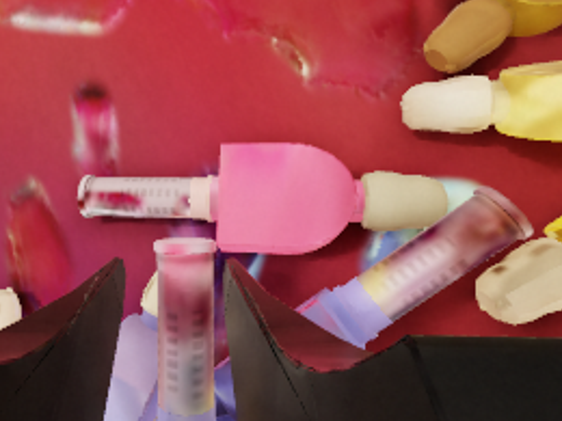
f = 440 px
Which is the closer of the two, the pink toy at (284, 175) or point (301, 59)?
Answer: It's the pink toy at (284, 175).
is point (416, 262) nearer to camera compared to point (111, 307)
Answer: No
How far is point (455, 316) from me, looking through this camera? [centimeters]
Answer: 22.6 centimetres from the camera.
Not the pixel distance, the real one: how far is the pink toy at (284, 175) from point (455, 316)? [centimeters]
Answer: It's about 9.8 centimetres.
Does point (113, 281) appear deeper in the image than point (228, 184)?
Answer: No
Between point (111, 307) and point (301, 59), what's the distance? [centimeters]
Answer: ~18.3 centimetres
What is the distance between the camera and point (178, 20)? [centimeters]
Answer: 25.4 centimetres, roughly.
